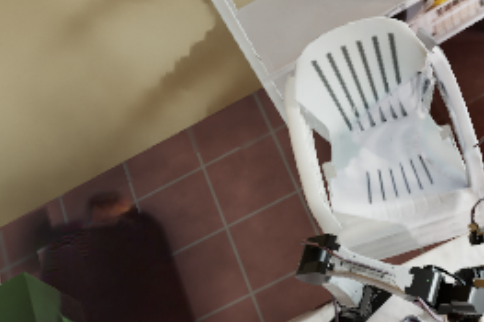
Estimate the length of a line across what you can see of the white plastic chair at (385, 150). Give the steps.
Physical span ≈ 73.2 cm
Edge pixels: (346, 23), (415, 248)
Span in pixels = √((415 − 346)² + (248 − 23)²) = 235 px
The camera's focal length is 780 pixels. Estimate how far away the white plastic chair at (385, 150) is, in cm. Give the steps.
Distance = focal length × physical span ÷ span in pixels = 780 × 73.2 ÷ 235 = 243.0 cm
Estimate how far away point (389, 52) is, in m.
2.305
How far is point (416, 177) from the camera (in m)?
2.459
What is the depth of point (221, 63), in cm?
315.5
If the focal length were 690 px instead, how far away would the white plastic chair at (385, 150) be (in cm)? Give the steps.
Distance = focal length × physical span ÷ span in pixels = 690 × 73.2 ÷ 235 = 214.9 cm
